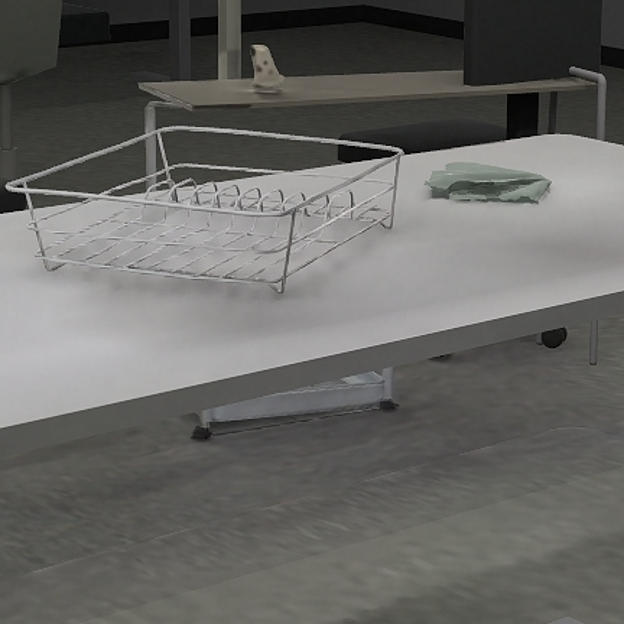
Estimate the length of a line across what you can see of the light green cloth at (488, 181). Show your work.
Real span ≈ 14.7 cm
Edge pixels: (430, 177), (548, 187)
Apparent span = sqrt((548 - 430)^2 + (187 - 177)^2) = 118 px
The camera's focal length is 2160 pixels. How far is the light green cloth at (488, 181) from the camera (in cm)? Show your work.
Depth = focal length * real span / apparent span = 2160 * 14.7 / 118 = 269.1 cm
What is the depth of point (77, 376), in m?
1.887
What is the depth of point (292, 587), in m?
3.417
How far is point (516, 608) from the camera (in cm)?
335.7
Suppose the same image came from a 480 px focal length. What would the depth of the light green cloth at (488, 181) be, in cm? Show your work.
Depth = focal length * real span / apparent span = 480 * 14.7 / 118 = 59.8 cm
